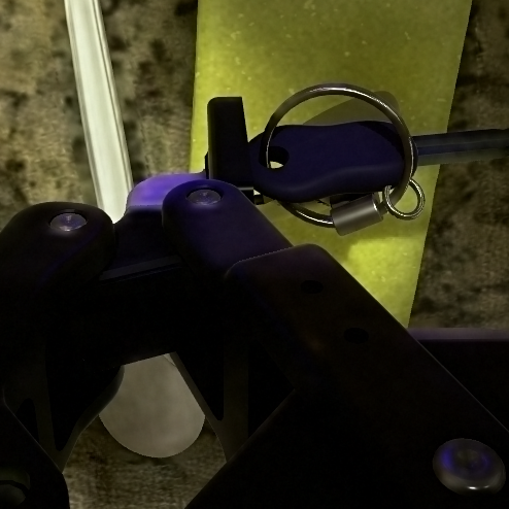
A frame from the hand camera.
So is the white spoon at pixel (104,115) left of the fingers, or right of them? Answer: Left.
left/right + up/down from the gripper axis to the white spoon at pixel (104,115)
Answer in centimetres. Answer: Left: 6.6 cm and down: 2.6 cm.
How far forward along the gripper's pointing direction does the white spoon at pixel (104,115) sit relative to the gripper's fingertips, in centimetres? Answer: Around 6.9 cm.
